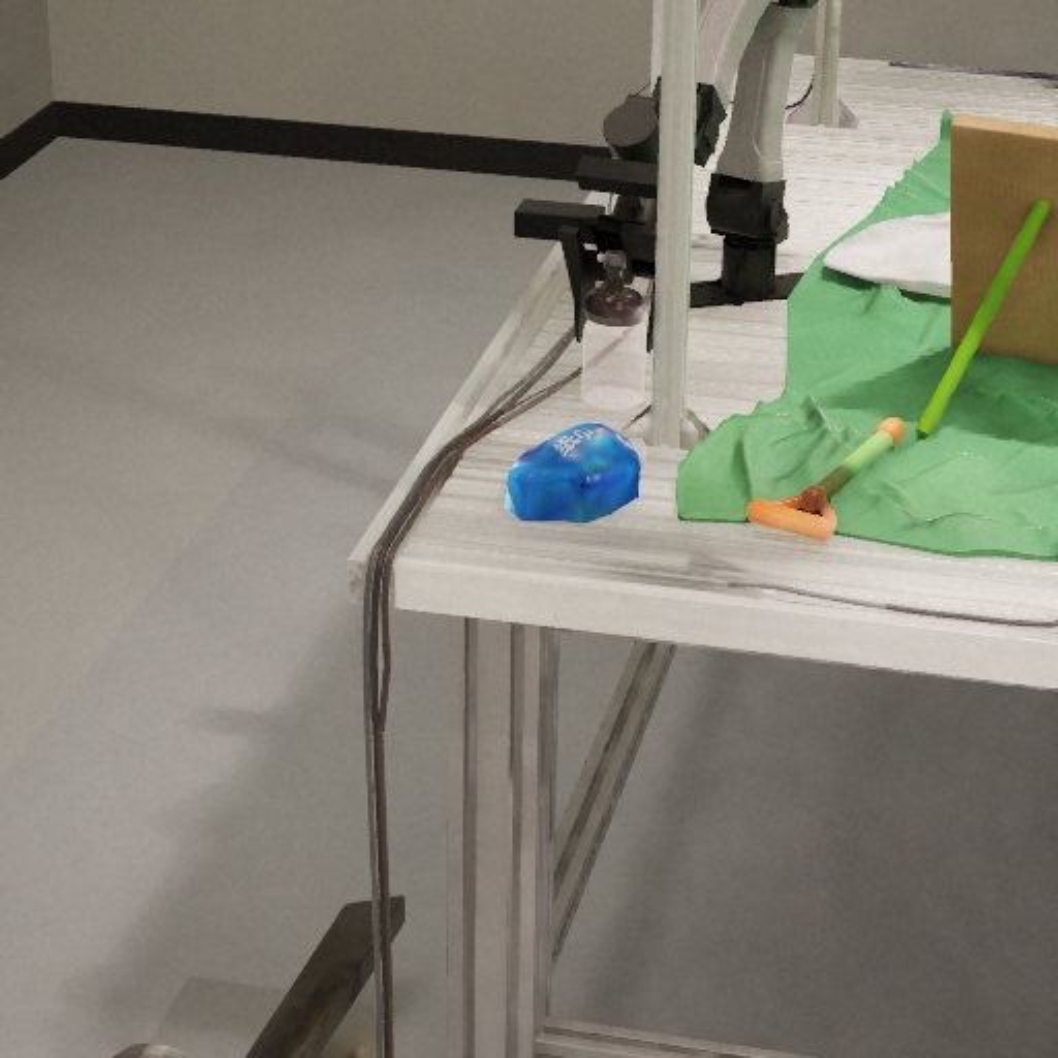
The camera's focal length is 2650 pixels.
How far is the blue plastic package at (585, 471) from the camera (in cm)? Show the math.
Actual size ≈ 12.6 cm
Endpoints: (510, 469), (640, 474)
Apparent size = √((640 − 510)² + (474 − 469)²) = 130 px
Distance = focal length × actual size / apparent size = 2650 × 12.6 / 130 = 256.8 cm
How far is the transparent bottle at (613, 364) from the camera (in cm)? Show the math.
Actual size ≈ 8.8 cm
Endpoints: (612, 409), (615, 326)
Apparent size = √((615 − 612)² + (409 − 326)²) = 83 px
Distance = focal length × actual size / apparent size = 2650 × 8.8 / 83 = 281.0 cm
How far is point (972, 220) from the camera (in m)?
2.74
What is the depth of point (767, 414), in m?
2.69
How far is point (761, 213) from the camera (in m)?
2.97
